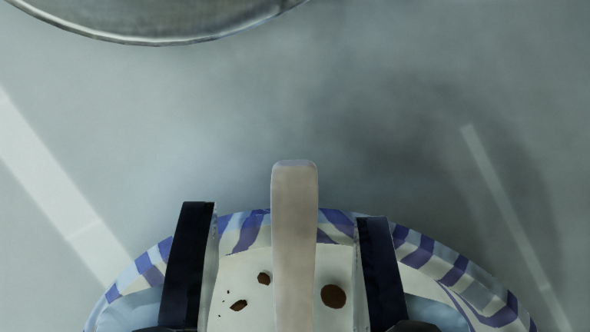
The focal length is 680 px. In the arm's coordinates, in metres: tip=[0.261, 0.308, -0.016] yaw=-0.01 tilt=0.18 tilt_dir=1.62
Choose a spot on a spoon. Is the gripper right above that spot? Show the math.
Spoon: pixel (285, 214)
Where the gripper would land: (288, 218)
Gap right in the picture ≈ -0.001 m
Gap up in the picture ≈ 0.002 m
Picture right, in the arm's axes = (cos(yaw), sin(yaw)) = (cos(-0.01), sin(-0.01)) = (1.000, -0.010)
Picture up, in the arm's axes = (-sin(yaw), cos(yaw)) = (0.010, 1.000)
Move = gap right × picture right + gap up × picture up = -0.001 × (1.000, -0.010) + 0.002 × (0.010, 1.000) = (-0.001, 0.002) m
Goal = tip + move = (0.261, 0.308) + (-0.001, 0.002) = (0.260, 0.310) m
Length of the move = √((-0.001)² + 0.002²) = 0.002 m
Lined up (within 0.02 m)? 0.002 < 0.02, so yes
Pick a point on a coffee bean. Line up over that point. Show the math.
Coffee bean: pixel (331, 296)
Where the gripper would land: (288, 218)
Gap right in the picture ≈ 0.012 m
Gap up in the picture ≈ -0.048 m
Picture right, in the arm's axes = (cos(yaw), sin(yaw)) = (cos(-0.01), sin(-0.01)) = (1.000, -0.010)
Picture up, in the arm's axes = (-sin(yaw), cos(yaw)) = (0.010, 1.000)
Move = gap right × picture right + gap up × picture up = 0.012 × (1.000, -0.010) + (-0.048) × (0.010, 1.000) = (0.012, -0.048) m
Goal = tip + move = (0.261, 0.308) + (0.012, -0.048) = (0.273, 0.260) m
Length of the move = √(0.012² + (-0.048)²) = 0.049 m
Lined up to begin with (within 0.02 m)? 0.049 ≥ 0.02, so no
